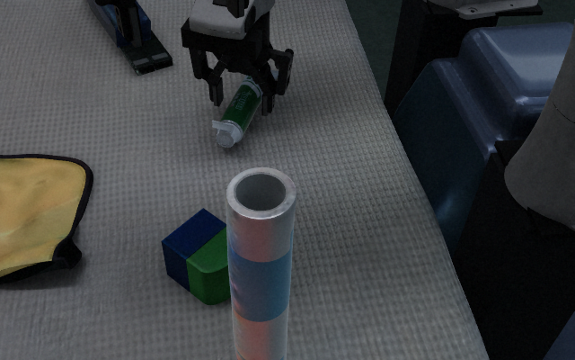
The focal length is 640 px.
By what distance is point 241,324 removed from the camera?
0.50m

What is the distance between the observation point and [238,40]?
72.0 cm

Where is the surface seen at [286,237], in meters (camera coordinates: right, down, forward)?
(-0.001, 0.038, 0.422)

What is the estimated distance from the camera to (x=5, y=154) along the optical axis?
85.3 centimetres

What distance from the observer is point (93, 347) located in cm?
66.1

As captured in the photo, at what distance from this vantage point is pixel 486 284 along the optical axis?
932 millimetres

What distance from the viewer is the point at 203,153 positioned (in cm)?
86.8

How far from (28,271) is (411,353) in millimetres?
434

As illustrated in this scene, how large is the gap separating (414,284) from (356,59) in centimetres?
42.9

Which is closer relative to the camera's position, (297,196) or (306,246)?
(306,246)

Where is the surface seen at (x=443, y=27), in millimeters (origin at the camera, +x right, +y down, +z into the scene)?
(286, -279, 1164)

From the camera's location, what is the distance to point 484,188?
92.0 centimetres

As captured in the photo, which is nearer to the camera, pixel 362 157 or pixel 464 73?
pixel 362 157

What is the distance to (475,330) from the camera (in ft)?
2.27

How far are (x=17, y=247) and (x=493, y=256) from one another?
0.63 meters

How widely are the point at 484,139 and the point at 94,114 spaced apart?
58.6 centimetres
